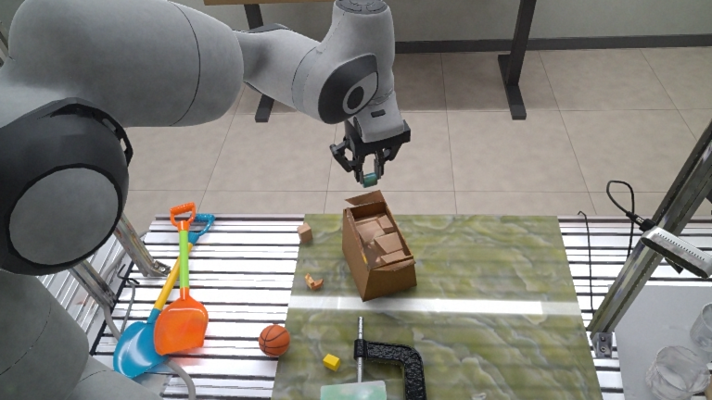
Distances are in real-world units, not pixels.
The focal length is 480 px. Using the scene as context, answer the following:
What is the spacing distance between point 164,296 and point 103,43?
81.1 centimetres

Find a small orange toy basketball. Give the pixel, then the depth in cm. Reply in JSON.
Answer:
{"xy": [276, 340], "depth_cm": 91.5}

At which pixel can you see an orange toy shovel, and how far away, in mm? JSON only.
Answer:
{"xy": [189, 320], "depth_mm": 968}

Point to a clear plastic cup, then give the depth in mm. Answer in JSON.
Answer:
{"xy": [675, 371], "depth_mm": 877}

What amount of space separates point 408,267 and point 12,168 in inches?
30.16

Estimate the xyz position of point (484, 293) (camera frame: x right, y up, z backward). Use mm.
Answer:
(272, -200, -1017)

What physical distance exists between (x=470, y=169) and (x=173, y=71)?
6.780ft

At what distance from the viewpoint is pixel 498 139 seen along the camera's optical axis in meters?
2.461

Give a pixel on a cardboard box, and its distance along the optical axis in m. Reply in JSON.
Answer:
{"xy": [368, 283], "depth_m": 0.960}

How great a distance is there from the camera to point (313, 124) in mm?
2640

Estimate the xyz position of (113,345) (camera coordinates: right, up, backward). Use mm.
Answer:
(-502, -302, -992)

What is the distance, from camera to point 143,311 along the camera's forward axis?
1.043m

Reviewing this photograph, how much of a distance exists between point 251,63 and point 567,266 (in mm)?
803

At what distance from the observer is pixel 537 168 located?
90.57 inches

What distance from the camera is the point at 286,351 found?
0.959 meters

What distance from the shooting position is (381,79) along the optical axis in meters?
0.685

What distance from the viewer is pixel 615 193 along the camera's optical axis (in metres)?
2.167

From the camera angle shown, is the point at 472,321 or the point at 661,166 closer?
the point at 472,321

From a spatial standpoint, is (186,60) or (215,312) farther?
(215,312)

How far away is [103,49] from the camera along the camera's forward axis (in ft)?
1.108

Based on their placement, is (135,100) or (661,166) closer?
(135,100)
